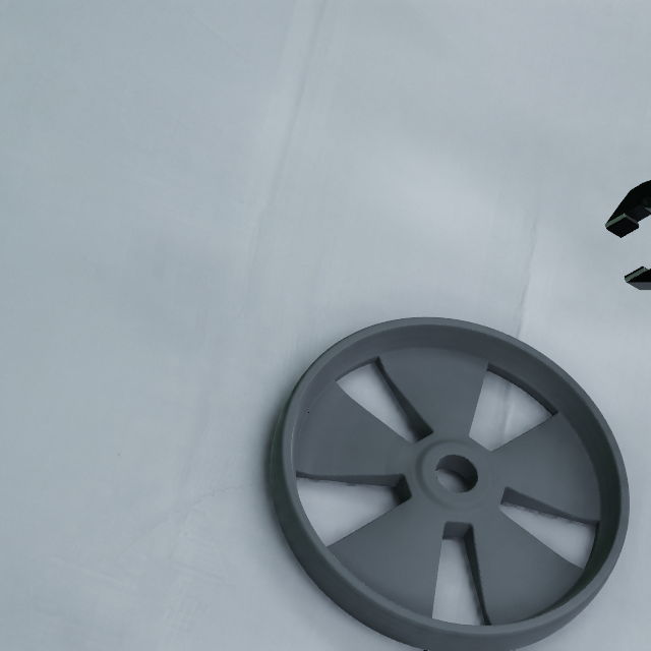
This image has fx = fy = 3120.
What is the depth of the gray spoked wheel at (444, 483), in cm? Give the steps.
Physical size ≈ 28.9 cm
Edge pixels: (290, 391), (606, 580)
Size in pixels = √((606 - 290)² + (580 - 391)²) = 368 px
Distance = focal length × physical size / size in pixels = 3120 × 28.9 / 368 = 245.0 cm
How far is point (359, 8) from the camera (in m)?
2.74
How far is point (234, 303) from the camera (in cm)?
253.3
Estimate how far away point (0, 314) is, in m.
2.46
